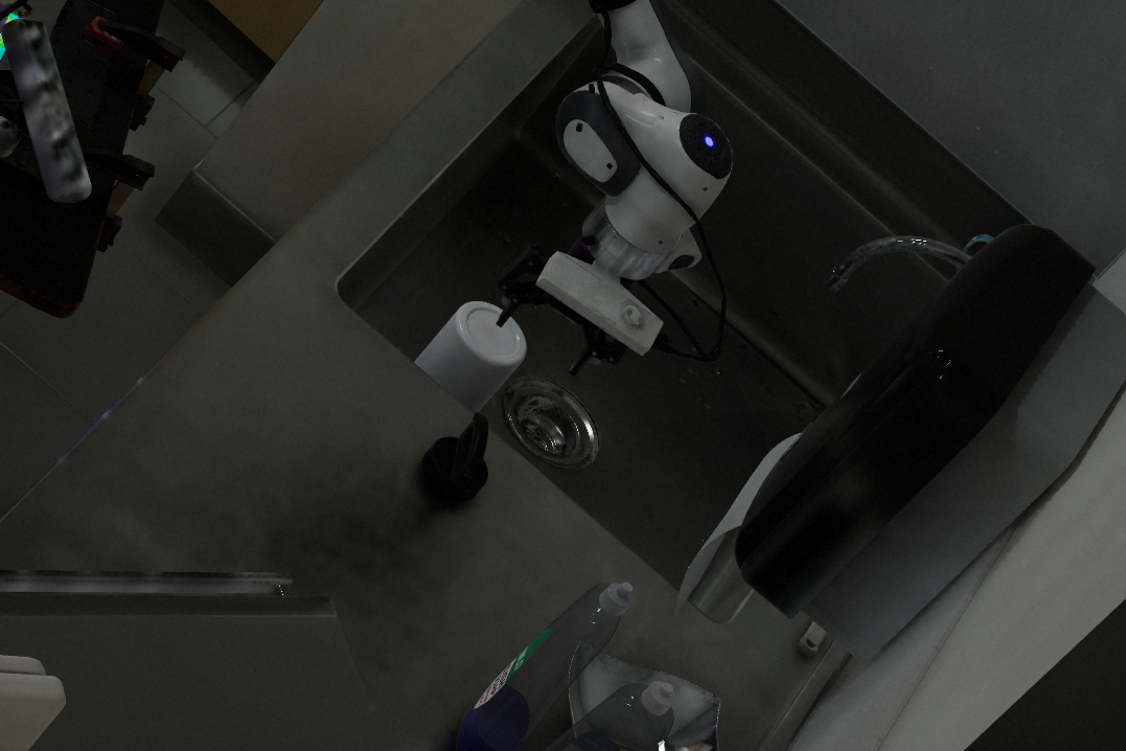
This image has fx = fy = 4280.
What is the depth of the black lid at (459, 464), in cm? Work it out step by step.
Actual span ≈ 7.8 cm
Edge pixels: (435, 489), (488, 436)
Span in pixels = √((488 − 435)² + (489 − 436)²) = 75 px
Depth = focal length × actual span ÷ span in pixels = 4280 × 7.8 ÷ 75 = 445.1 cm
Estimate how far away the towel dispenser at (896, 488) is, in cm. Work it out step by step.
Actual span ≈ 45.4 cm
Edge pixels: (778, 610), (1093, 286)
Span in pixels = √((1093 − 778)² + (610 − 286)²) = 452 px
Depth = focal length × actual span ÷ span in pixels = 4280 × 45.4 ÷ 452 = 429.9 cm
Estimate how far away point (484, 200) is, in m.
5.204
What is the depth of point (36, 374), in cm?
543.0
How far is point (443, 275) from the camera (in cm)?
507.3
